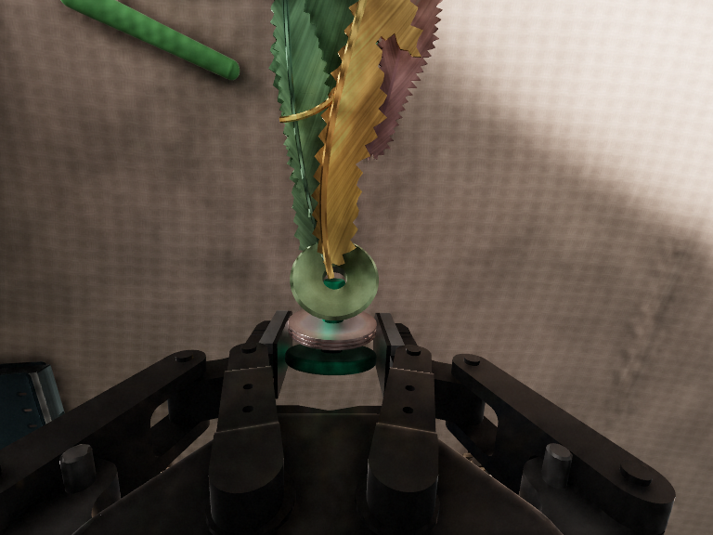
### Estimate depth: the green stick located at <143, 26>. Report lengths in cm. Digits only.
17.4

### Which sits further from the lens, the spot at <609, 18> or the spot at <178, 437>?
spot at <609, 18>

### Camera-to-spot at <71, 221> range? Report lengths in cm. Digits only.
20.7

